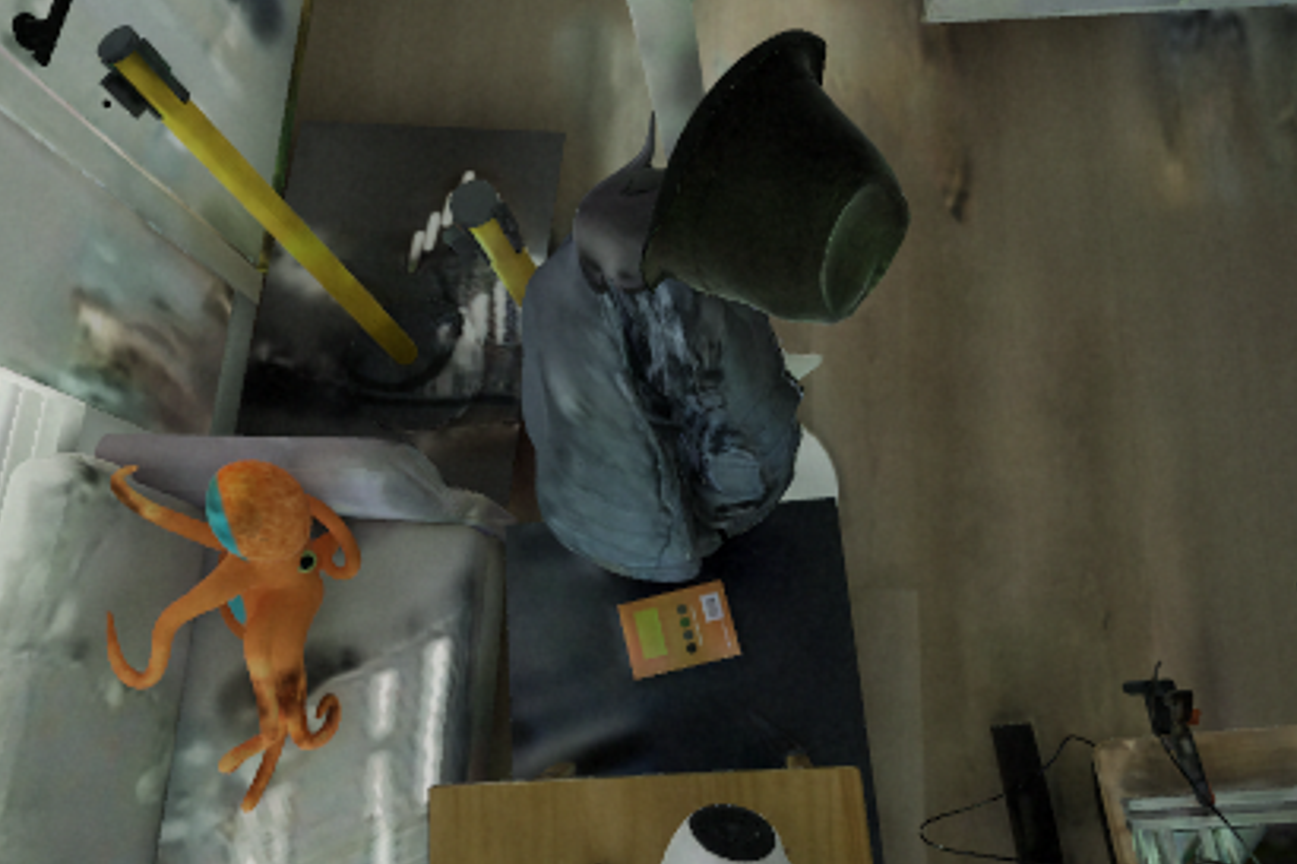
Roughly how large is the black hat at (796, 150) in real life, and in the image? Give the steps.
Actual size: about 19.4 cm
Opposite edges: (757, 309), (824, 41)
Apparent size = sqrt((824 - 757)^2 + (309 - 41)^2) = 276 px
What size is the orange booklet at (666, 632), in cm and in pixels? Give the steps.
Actual size: about 18.8 cm
Opposite edges: (626, 643), (730, 617)
Apparent size = sqrt((730 - 626)^2 + (643 - 617)^2) = 107 px
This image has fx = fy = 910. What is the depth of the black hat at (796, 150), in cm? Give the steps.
Distance = focal length * actual size / apparent size = 910 * 19.4 / 276 = 64.0 cm
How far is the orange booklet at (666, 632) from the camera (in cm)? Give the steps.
Distance = focal length * actual size / apparent size = 910 * 18.8 / 107 = 159.9 cm
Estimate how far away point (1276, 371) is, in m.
1.907
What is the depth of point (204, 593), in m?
1.493
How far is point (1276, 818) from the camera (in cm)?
112.2
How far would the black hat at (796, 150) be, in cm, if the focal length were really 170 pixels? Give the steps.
Distance = focal length * actual size / apparent size = 170 * 19.4 / 276 = 11.9 cm
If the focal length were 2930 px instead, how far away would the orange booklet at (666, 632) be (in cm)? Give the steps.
Distance = focal length * actual size / apparent size = 2930 * 18.8 / 107 = 514.8 cm
